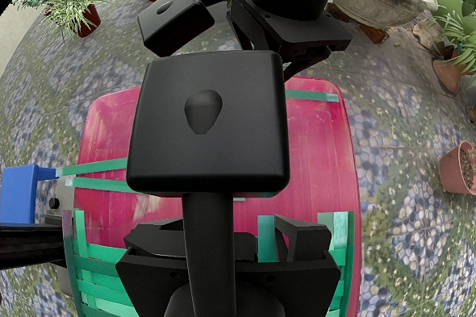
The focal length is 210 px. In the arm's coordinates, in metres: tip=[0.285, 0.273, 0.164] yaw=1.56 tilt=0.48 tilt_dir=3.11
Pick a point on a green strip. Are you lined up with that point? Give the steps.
Green strip: at (331, 96)
Where the gripper would land: (238, 219)
Gap right in the image ≈ 0.135 m
Gap up in the image ≈ 0.175 m
Image right, in the arm's axes = (cos(yaw), sin(yaw)) = (cos(1.56), sin(1.56)) = (0.011, 1.000)
Image up, in the arm's axes = (-sin(yaw), cos(yaw)) = (-1.000, 0.011)
Move = gap right · image right + gap up · image up = 0.135 · (0.011, 1.000) + 0.175 · (-1.000, 0.011) = (-0.174, 0.137) m
Goal = tip + move = (0.285, 0.273) + (-0.174, 0.137) = (0.111, 0.410) m
Distance to move = √((-0.174)² + 0.137²) = 0.221 m
Lined up (within 0.02 m)? 0.221 ≥ 0.02, so no
